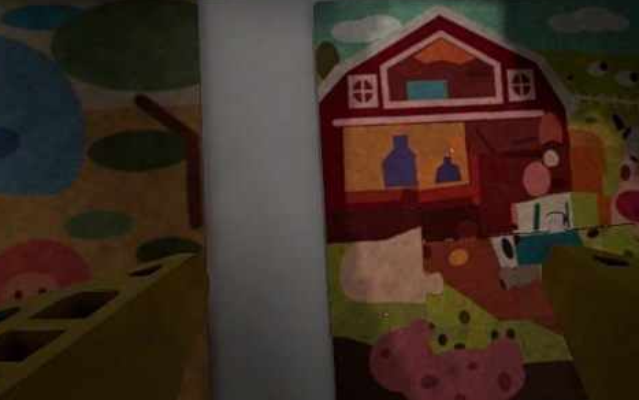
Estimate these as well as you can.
1. Of the point at (552,265) and the point at (448,363), which is a longer way from the camera?
point at (448,363)
2. Estimate how far the point at (472,13) lies from the point at (552,265) in the physical scene. Measure in cm. Just the number.
16
3. Roughly how far is the point at (349,384) from the point at (505,134) in the actual scene, in cm? Just the number.
16
